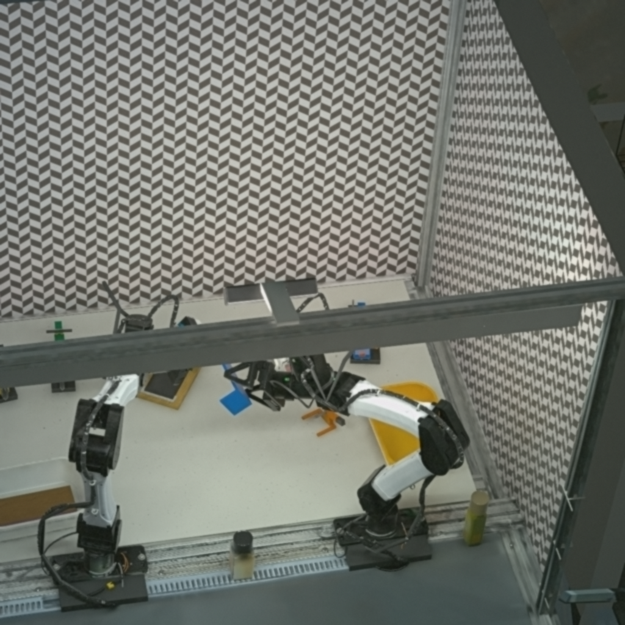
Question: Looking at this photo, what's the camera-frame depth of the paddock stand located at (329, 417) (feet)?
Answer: 15.0

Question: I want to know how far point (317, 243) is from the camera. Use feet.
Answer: 15.9

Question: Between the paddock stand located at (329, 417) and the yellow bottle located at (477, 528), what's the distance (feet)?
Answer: 1.5

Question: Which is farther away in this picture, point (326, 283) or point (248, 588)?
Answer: point (326, 283)

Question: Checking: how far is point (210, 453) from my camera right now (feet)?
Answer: 14.8

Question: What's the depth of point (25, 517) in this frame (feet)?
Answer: 14.2

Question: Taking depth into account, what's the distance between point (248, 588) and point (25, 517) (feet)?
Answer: 1.6

